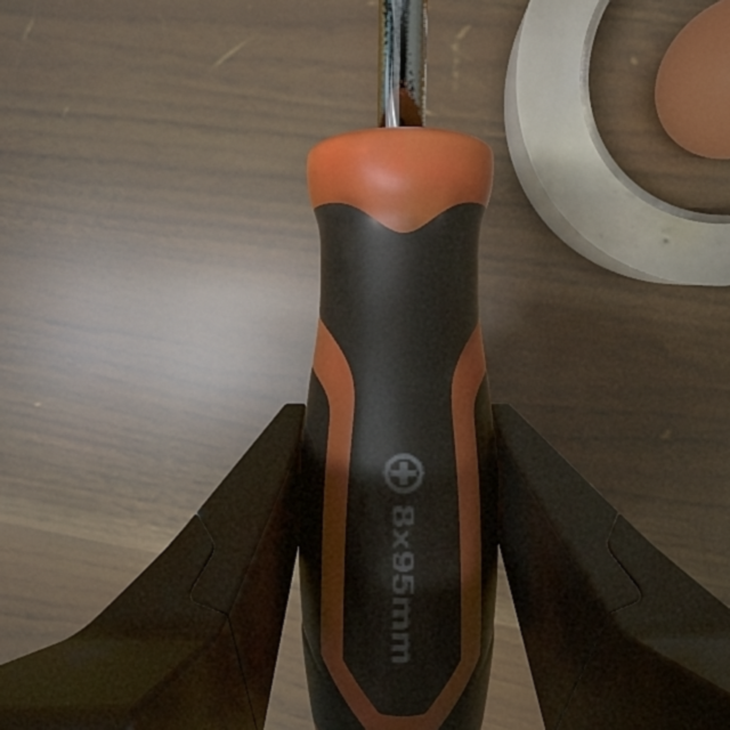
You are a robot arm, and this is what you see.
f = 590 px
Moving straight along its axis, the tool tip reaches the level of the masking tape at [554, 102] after 85mm.
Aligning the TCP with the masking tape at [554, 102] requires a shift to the right.
